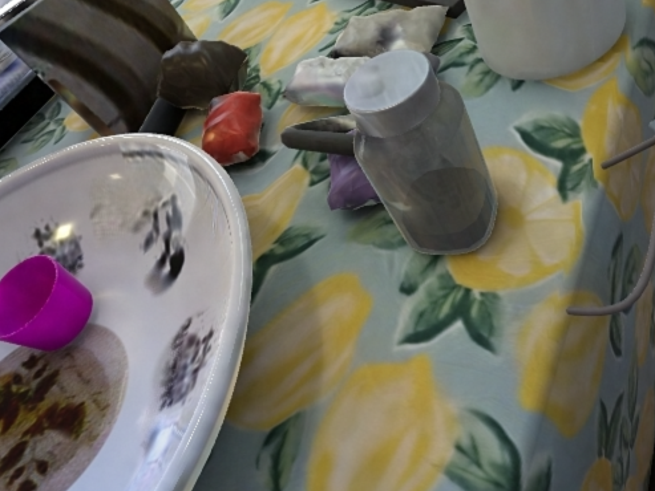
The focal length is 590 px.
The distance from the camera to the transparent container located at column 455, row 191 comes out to 26.9 centimeters.
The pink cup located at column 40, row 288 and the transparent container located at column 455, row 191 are 29.0 centimeters apart.
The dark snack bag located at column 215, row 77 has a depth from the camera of 46.1 centimeters.
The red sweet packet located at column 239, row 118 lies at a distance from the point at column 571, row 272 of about 25.7 centimeters.
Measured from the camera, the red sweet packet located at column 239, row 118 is 42.4 centimeters away.
